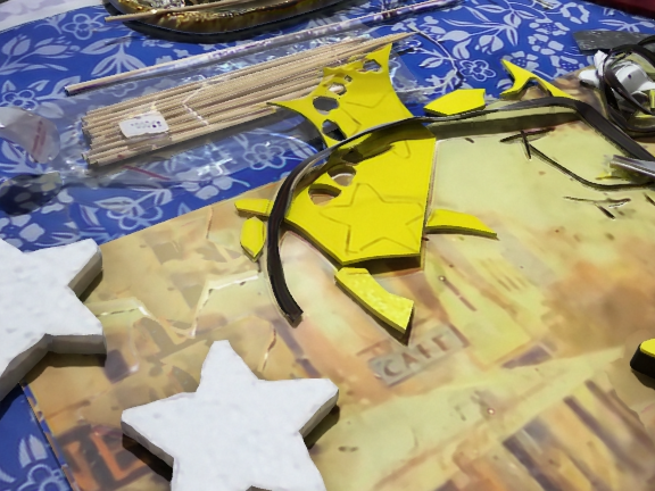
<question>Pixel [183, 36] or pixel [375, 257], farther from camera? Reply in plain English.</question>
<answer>Pixel [183, 36] lies farther out.</answer>
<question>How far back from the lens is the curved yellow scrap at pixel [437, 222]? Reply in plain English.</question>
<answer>It's roughly 393 millimeters from the lens.</answer>
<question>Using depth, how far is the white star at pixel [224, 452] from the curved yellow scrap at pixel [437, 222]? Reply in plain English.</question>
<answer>About 155 millimeters apart.</answer>
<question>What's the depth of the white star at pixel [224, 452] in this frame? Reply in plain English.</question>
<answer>295 millimeters.</answer>
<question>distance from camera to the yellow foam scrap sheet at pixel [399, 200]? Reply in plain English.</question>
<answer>400 millimeters, roughly.</answer>
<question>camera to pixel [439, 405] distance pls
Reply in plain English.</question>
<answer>Maybe 327 millimeters.</answer>
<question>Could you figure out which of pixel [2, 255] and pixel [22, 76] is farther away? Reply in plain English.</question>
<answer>Pixel [22, 76], by depth.</answer>
